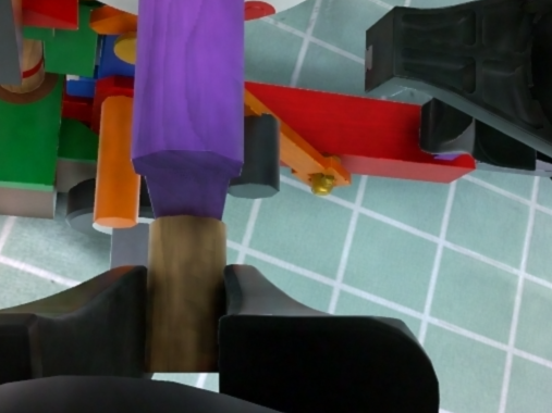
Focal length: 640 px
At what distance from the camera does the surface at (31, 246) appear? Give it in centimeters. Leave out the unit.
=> 25.6
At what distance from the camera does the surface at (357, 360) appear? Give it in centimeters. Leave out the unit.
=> 6.8
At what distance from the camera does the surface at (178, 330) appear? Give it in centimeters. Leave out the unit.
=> 12.1
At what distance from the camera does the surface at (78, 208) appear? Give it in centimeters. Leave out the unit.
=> 22.6
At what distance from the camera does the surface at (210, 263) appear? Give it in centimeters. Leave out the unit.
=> 12.6
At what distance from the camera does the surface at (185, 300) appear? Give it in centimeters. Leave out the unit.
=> 12.2
